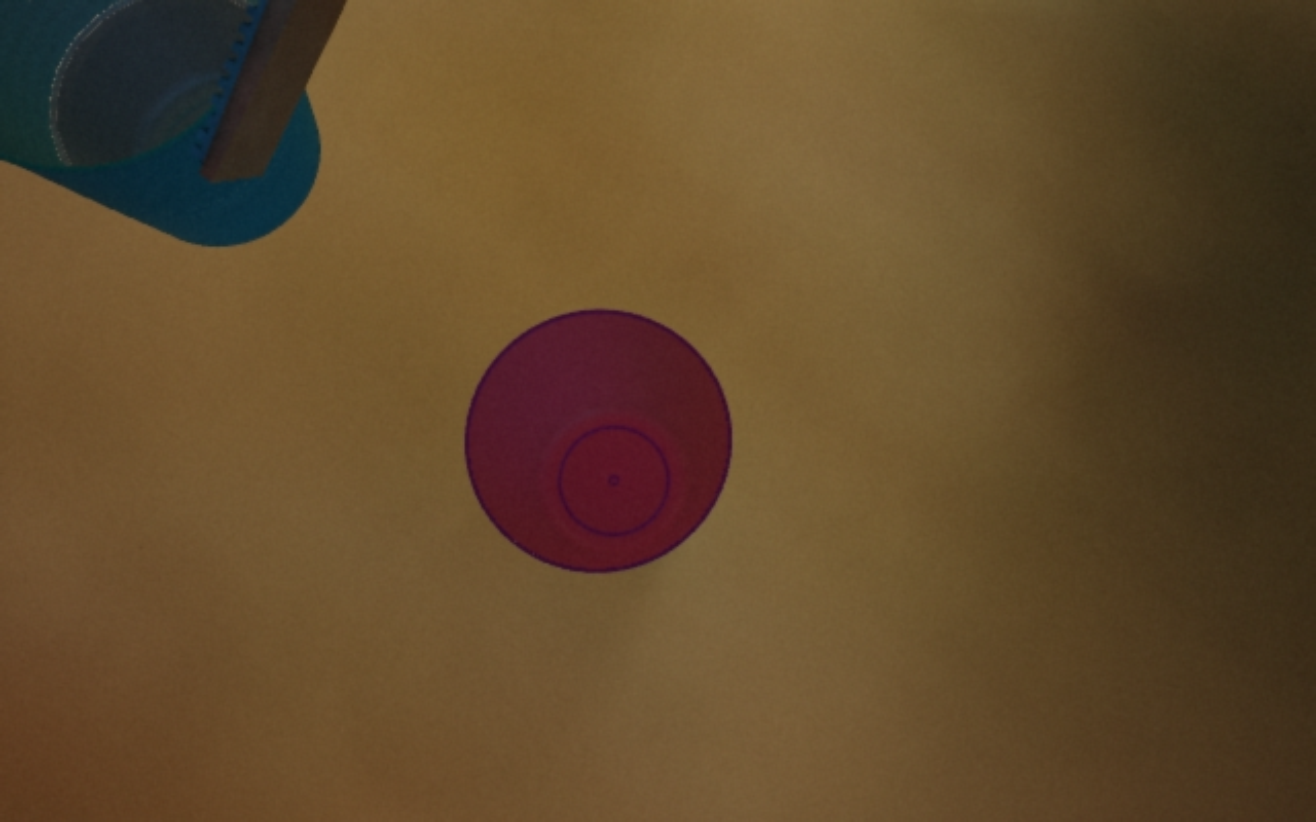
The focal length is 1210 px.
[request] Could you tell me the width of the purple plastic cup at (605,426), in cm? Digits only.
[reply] 8
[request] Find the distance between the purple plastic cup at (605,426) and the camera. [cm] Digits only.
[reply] 42
